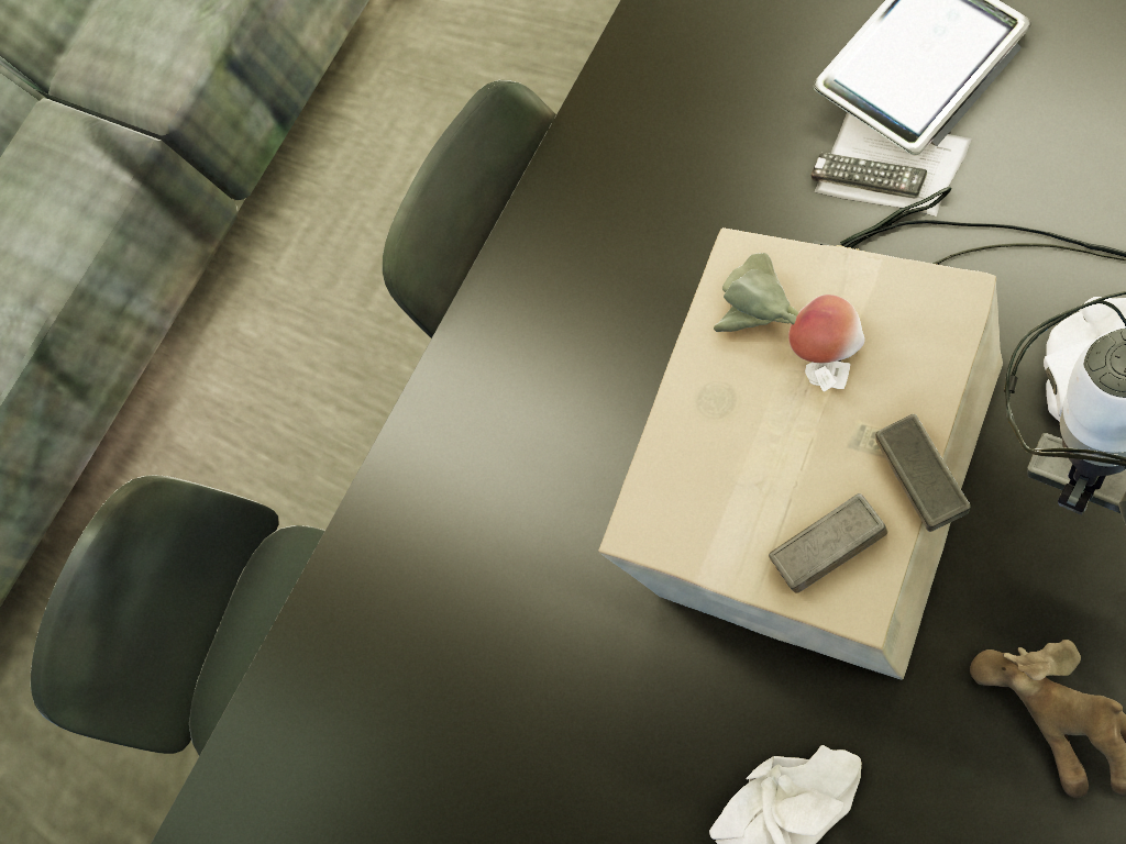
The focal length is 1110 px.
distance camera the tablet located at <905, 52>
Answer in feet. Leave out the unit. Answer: 5.6
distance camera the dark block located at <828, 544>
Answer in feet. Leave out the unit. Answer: 4.1
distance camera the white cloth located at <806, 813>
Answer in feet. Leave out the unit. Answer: 4.5
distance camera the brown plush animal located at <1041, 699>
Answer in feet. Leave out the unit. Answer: 4.4
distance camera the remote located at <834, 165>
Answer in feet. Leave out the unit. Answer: 5.6
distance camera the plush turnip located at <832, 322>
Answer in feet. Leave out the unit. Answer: 4.2
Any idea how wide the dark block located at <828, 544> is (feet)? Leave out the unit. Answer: 0.2
